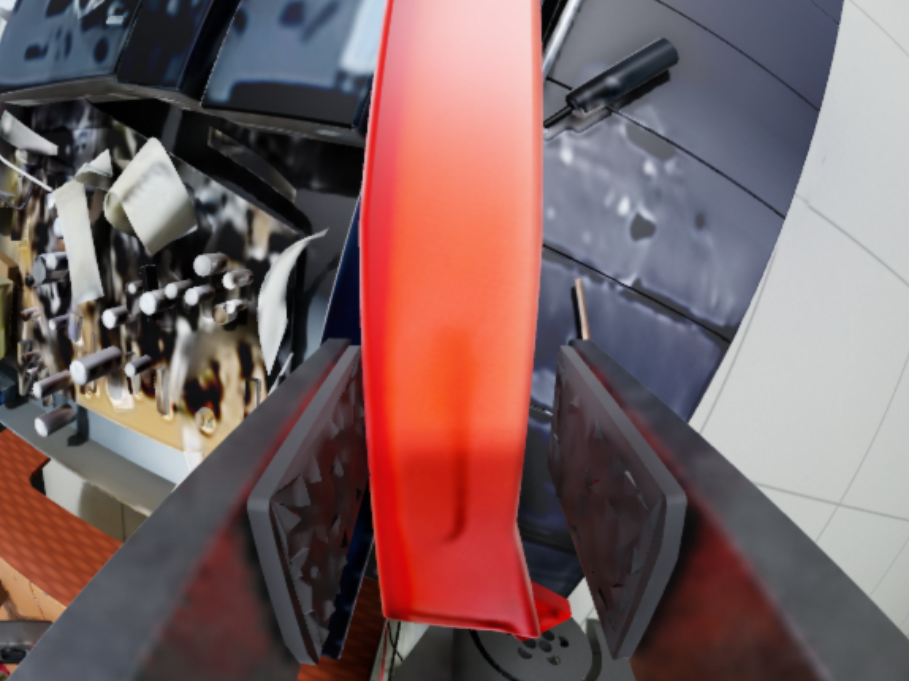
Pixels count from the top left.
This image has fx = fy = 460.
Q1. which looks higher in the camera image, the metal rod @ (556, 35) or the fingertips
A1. the metal rod @ (556, 35)

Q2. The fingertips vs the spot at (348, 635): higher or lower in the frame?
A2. higher

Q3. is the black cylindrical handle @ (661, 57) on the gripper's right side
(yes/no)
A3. yes

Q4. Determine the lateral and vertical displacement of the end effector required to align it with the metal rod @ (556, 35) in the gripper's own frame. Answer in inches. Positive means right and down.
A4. 1.4, -3.9

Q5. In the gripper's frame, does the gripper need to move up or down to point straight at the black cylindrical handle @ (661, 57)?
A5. up

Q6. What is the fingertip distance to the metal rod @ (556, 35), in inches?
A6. 5.5

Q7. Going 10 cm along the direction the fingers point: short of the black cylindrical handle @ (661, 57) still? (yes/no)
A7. no

